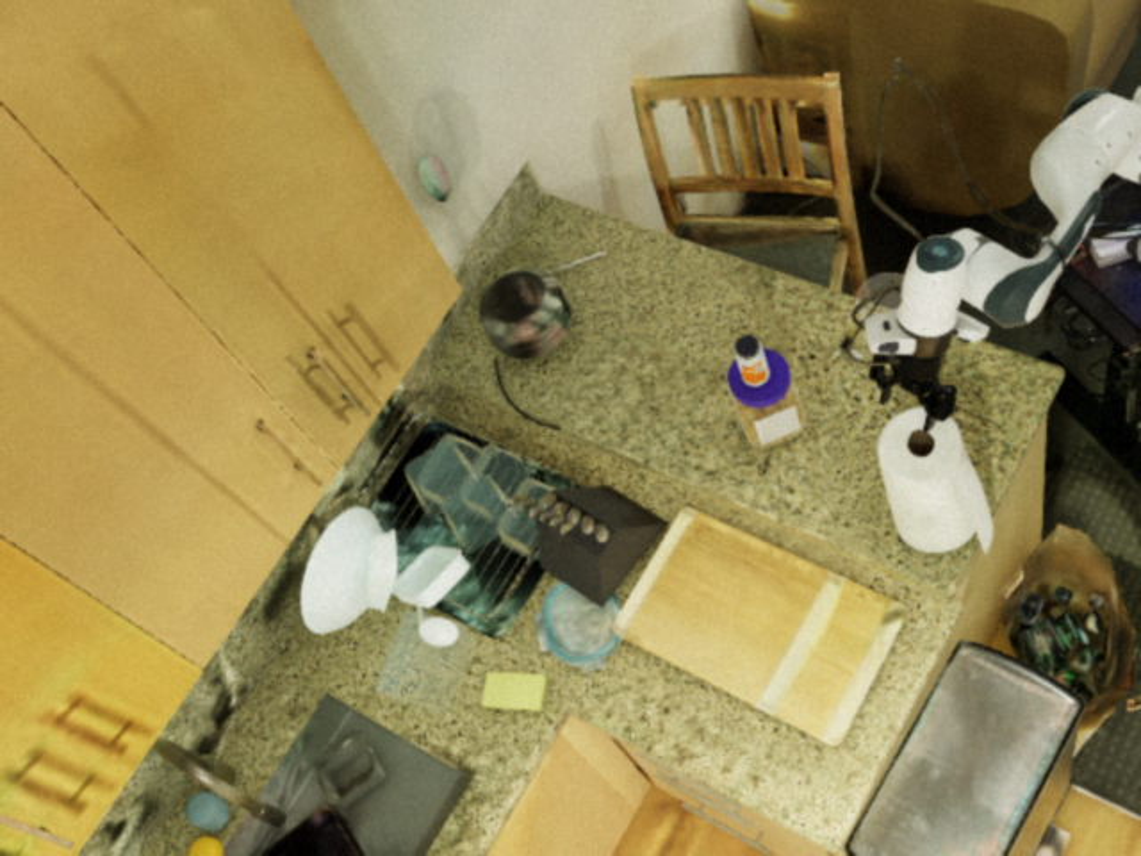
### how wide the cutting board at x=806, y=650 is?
approximately 1 ft

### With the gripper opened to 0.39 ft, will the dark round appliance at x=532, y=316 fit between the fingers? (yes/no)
no

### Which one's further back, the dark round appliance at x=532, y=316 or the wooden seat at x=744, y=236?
the wooden seat

